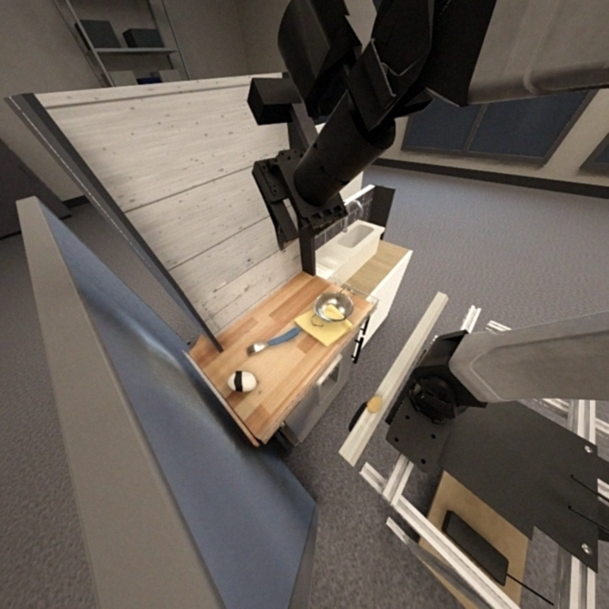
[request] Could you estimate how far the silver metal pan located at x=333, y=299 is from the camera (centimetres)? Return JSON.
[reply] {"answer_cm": 51.4}
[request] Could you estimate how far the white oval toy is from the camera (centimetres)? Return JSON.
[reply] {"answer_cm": 37.5}
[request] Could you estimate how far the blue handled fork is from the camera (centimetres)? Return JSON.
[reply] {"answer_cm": 44.6}
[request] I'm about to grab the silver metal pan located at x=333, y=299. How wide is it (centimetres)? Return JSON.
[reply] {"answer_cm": 9.6}
